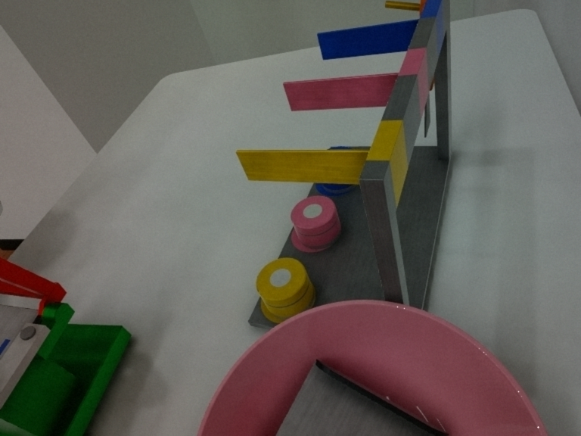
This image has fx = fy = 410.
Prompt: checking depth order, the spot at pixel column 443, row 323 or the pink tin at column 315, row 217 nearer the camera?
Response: the spot at pixel column 443, row 323

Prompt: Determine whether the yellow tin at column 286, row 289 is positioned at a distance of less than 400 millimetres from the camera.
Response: yes

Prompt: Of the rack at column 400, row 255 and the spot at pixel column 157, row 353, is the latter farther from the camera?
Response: yes

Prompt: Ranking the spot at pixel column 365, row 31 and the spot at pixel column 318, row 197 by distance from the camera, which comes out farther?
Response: the spot at pixel column 318, row 197

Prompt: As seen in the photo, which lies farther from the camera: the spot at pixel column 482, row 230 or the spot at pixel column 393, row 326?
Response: the spot at pixel column 482, row 230

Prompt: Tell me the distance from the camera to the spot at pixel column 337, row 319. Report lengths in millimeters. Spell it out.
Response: two hundred twenty-seven millimetres

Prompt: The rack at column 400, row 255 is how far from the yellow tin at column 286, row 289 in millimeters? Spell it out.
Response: one hundred ten millimetres

